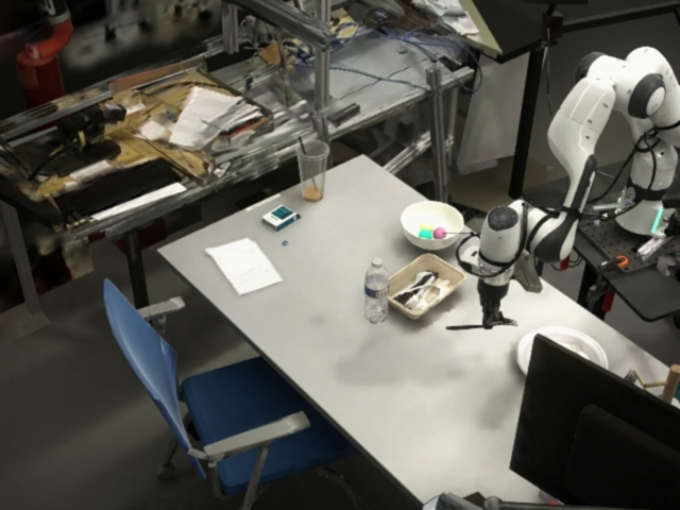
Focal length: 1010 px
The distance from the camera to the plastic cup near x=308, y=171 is 2.95 m.
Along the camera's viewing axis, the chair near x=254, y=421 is 2.77 m out.
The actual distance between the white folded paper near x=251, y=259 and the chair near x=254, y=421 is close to 0.45 m.
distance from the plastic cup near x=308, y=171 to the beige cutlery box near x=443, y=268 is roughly 0.51 m
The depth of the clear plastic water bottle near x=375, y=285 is 2.54 m.
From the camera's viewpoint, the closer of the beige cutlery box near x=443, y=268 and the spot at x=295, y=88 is the beige cutlery box near x=443, y=268.
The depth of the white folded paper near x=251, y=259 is 2.82 m.
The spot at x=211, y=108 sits 3.24 m from the camera.
